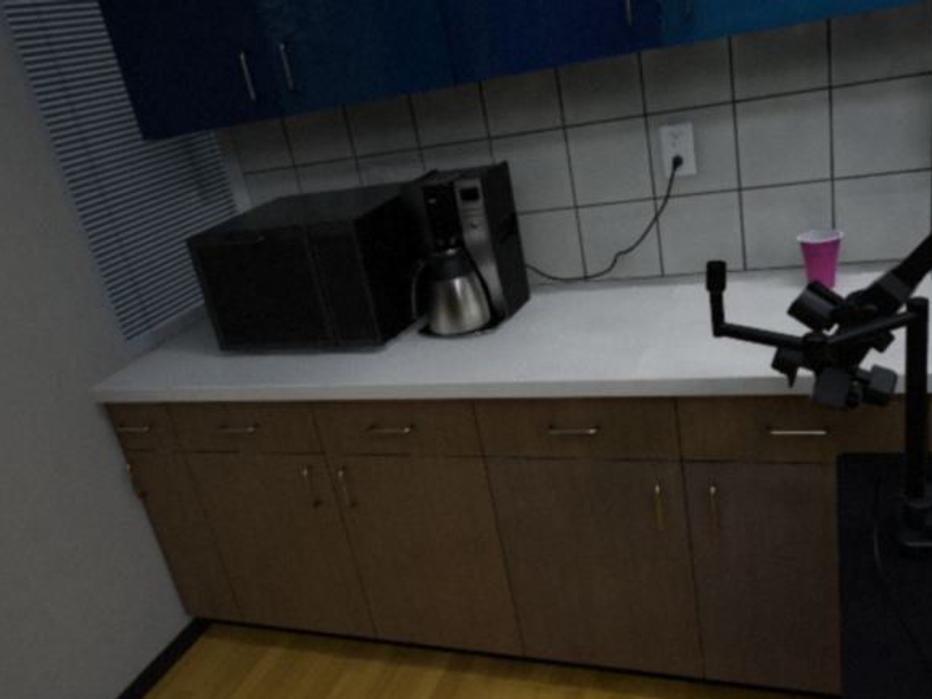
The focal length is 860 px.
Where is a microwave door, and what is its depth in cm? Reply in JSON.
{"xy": [268, 276], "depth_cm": 210.0}
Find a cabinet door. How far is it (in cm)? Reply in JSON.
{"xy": [288, 533], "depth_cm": 225.4}
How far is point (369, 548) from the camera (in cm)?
216.7
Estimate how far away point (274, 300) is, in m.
2.125
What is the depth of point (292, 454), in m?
2.127
